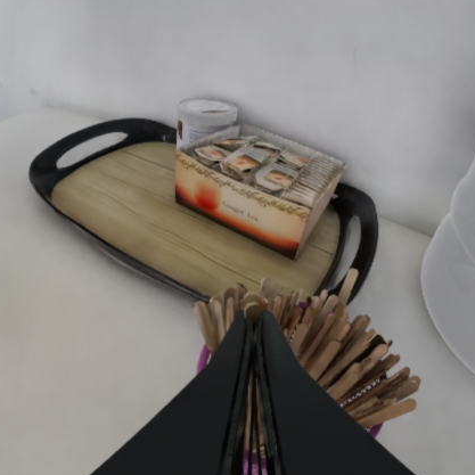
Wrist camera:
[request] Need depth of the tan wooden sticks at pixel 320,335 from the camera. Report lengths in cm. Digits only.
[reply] 14.9
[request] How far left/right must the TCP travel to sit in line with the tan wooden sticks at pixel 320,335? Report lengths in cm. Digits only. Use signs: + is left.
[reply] -3.5
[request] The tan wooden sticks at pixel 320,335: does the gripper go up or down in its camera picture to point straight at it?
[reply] down
